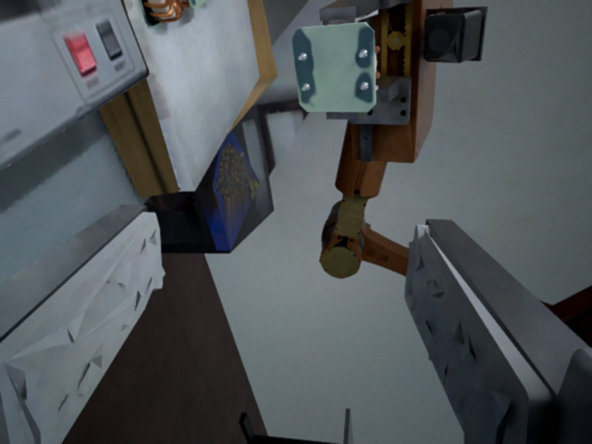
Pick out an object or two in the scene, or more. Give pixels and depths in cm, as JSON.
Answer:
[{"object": "coil", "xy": [342, 58], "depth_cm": 17.1}, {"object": "shallow rectangular box", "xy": [144, 159], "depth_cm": 32.1}]

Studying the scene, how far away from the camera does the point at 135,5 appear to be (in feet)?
0.848

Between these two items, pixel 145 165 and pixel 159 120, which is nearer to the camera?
pixel 159 120

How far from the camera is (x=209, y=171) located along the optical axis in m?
1.100

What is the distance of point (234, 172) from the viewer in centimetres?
123.9

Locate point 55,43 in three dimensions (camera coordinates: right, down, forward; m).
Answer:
(-0.112, -0.084, 0.189)

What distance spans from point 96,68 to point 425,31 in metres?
0.179

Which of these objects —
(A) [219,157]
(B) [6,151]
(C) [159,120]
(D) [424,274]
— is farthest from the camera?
(A) [219,157]

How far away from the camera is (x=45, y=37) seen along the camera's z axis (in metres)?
0.184

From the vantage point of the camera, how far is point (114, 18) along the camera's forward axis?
22.9cm

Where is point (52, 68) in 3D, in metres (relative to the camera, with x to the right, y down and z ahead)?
(-0.112, -0.071, 0.186)

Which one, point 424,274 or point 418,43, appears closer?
point 424,274

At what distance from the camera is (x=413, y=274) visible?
0.069 m

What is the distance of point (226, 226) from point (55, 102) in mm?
997

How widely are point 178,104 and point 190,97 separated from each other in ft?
0.077

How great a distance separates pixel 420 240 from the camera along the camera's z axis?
0.218ft

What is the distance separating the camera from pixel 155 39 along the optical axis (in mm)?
282

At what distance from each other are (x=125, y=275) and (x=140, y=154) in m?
0.287
